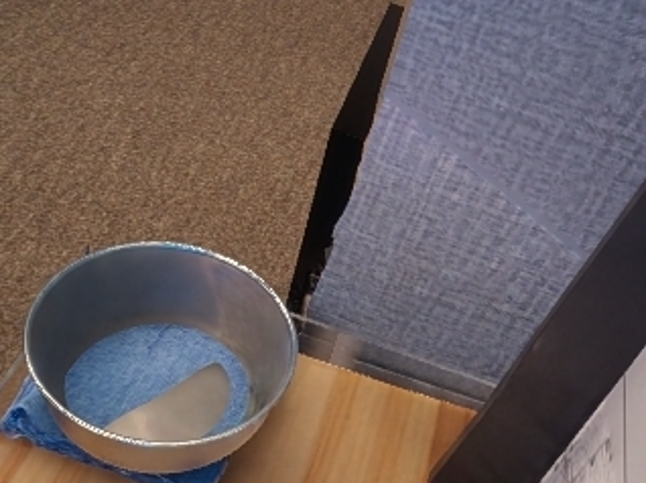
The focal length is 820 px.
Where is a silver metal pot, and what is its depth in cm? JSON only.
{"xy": [269, 343], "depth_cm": 40.1}
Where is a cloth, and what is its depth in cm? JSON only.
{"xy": [169, 358], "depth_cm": 40.3}
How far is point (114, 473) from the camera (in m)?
0.367
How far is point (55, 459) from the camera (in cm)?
36.4
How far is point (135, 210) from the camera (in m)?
1.222
